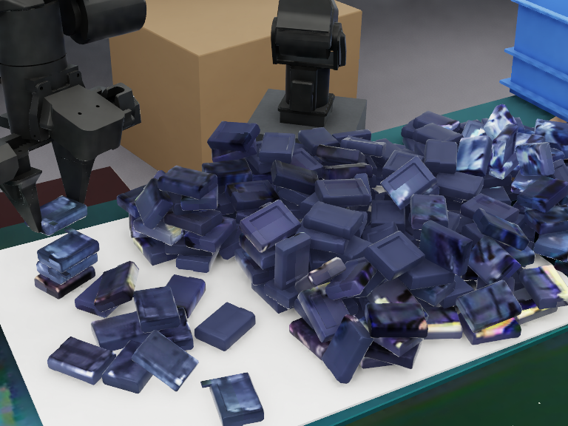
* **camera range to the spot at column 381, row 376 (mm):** 758
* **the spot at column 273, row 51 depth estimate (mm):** 1126
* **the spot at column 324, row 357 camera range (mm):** 763
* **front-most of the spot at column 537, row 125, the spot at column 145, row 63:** spot at column 537, row 125
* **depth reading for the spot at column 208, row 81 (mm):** 2262
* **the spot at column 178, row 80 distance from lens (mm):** 2318
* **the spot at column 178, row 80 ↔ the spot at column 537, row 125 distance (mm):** 1407
